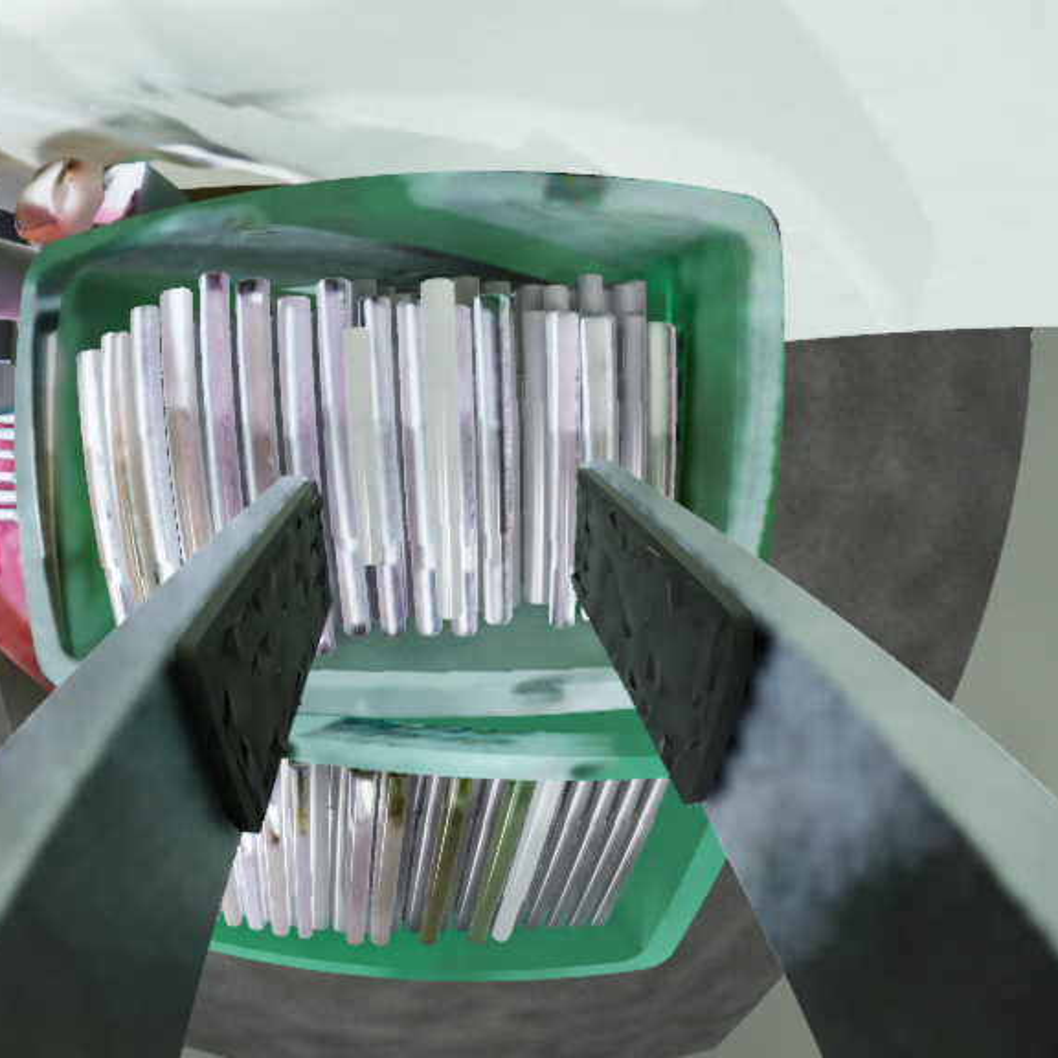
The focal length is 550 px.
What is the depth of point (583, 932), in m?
0.277
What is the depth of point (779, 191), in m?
0.194
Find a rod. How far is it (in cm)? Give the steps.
Location: (498, 524)
Edge pixels: (491, 294), (500, 624)
Size in pixels = √((500 − 491)² + (624 − 294)²) = 330 px
True size ≈ 12.7 cm
Distance from the camera = focal length × true size ÷ size in pixels = 550 × 12.7 ÷ 330 = 21.2 cm
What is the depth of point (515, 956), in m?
0.259
